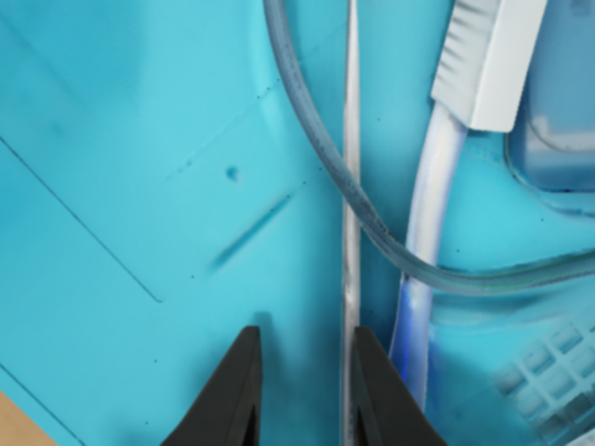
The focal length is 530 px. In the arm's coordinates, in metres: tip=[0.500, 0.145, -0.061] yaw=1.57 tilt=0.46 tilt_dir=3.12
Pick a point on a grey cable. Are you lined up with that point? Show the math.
Grey cable: at (289, 69)
Where the gripper would land: (306, 330)
Gap right in the picture: about -0.003 m
Gap up in the picture: about 0.054 m
Picture right, in the arm's axes = (cos(yaw), sin(yaw)) = (cos(1.57), sin(1.57)) = (0.001, 1.000)
Picture up, in the arm's axes = (-sin(yaw), cos(yaw)) = (-1.000, 0.001)
Move = gap right * picture right + gap up * picture up = -0.003 * (0.001, 1.000) + 0.054 * (-1.000, 0.001) = (-0.054, -0.003) m
Goal = tip + move = (0.500, 0.145) + (-0.054, -0.003) = (0.446, 0.142) m
Distance to move = sqrt((-0.054)^2 + (-0.003)^2) = 0.054 m
Lined up (within 0.02 m)? 0.054 >= 0.02, so no
